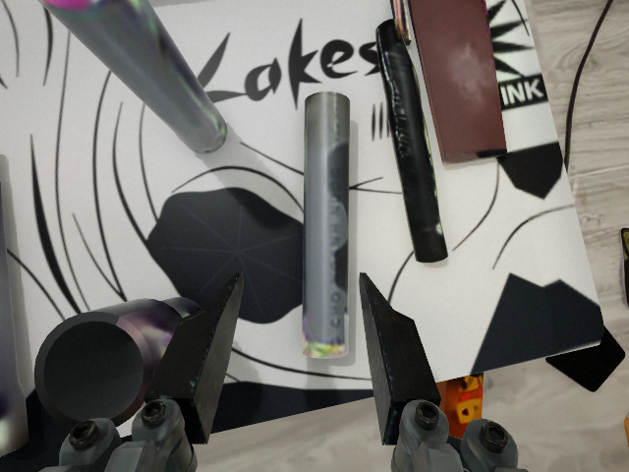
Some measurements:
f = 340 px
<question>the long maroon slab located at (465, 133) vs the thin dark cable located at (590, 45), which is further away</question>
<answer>The thin dark cable.</answer>
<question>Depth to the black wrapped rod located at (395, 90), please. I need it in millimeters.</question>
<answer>Roughly 201 mm.</answer>
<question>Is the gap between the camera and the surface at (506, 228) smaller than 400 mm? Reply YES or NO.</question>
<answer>YES.</answer>
